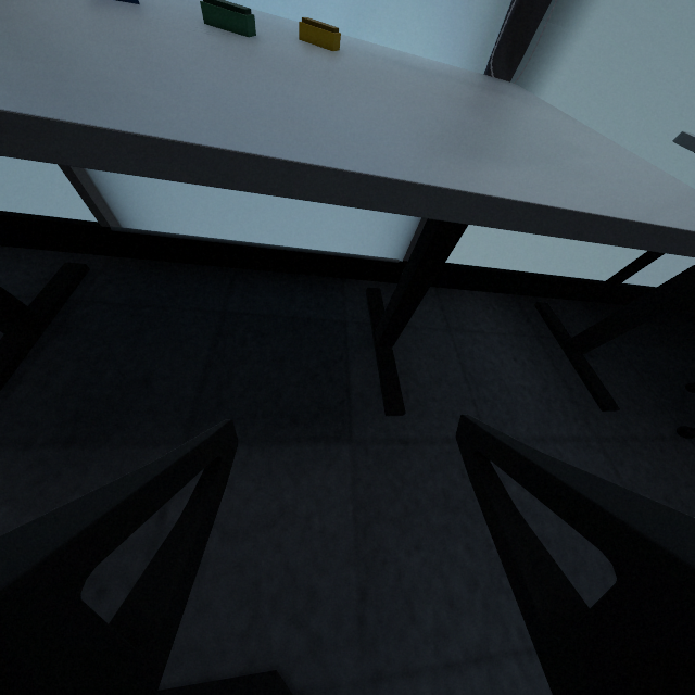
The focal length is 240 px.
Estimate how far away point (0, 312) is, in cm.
68.0
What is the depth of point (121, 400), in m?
0.731
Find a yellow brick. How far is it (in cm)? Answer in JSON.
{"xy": [318, 35], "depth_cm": 39.9}
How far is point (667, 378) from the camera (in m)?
1.232
